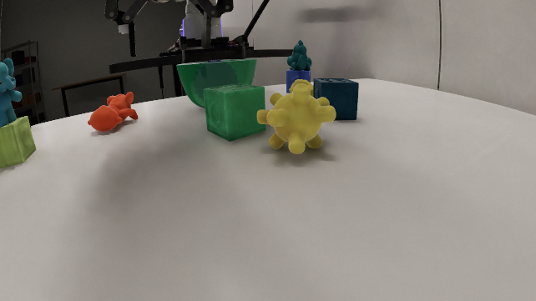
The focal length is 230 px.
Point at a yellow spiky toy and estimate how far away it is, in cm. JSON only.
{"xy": [295, 113], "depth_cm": 19.2}
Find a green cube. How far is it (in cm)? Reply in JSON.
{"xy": [236, 112], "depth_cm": 24.2}
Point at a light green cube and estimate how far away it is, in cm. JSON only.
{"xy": [23, 152], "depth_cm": 16.4}
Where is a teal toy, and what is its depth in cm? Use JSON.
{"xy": [300, 59], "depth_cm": 50.4}
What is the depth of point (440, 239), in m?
0.094
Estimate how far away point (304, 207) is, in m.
0.137
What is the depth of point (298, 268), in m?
0.092
